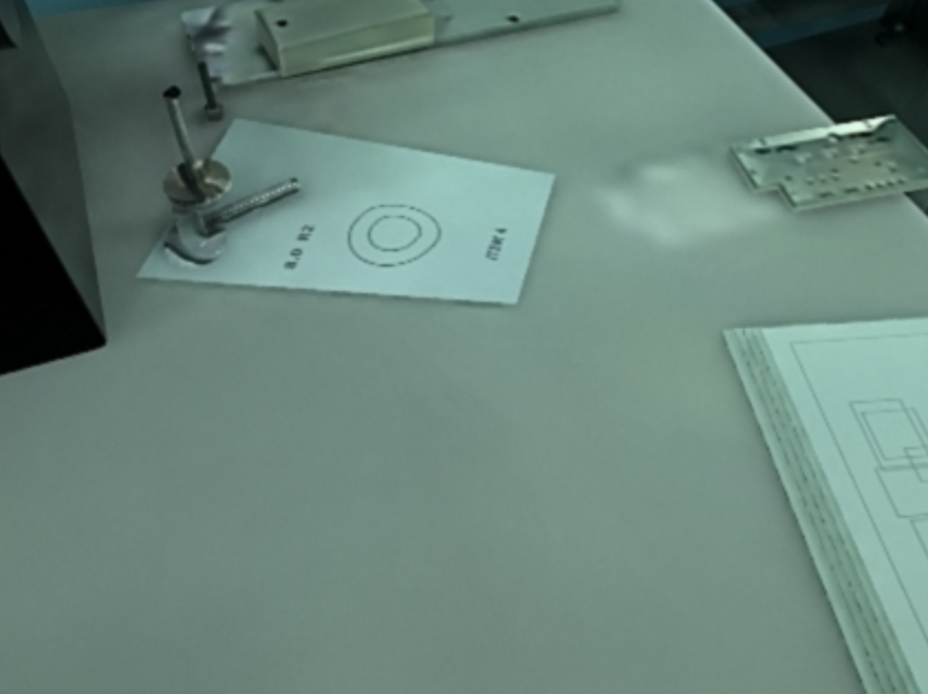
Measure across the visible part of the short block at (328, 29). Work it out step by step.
Actual span ≈ 11.3 cm
Endpoints: (262, 44), (427, 9)
Span in pixels = √((427 - 262)² + (44 - 9)²) = 169 px
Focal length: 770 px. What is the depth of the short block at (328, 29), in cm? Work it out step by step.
Depth = focal length · actual span / span in pixels = 770 · 11.3 / 169 = 51.5 cm
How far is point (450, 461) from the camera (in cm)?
35.6
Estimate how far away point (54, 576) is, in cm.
31.8
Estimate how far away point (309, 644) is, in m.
0.306
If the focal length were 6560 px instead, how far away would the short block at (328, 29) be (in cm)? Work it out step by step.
Depth = focal length · actual span / span in pixels = 6560 · 11.3 / 169 = 438.6 cm
